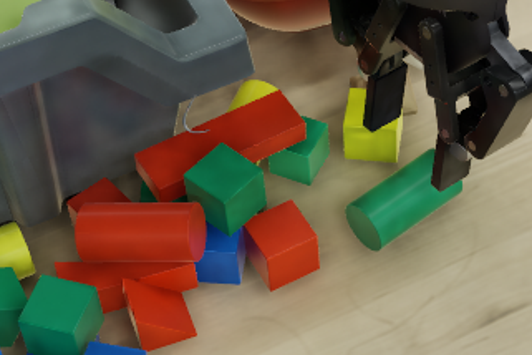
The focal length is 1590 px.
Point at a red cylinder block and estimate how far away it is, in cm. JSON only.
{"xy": [179, 226], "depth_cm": 79.2}
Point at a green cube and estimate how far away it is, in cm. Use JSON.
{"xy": [62, 334], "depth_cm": 77.1}
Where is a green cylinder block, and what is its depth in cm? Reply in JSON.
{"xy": [403, 196], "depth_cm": 84.5}
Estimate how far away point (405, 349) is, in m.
0.818
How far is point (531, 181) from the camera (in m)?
0.890
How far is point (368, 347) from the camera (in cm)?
81.8
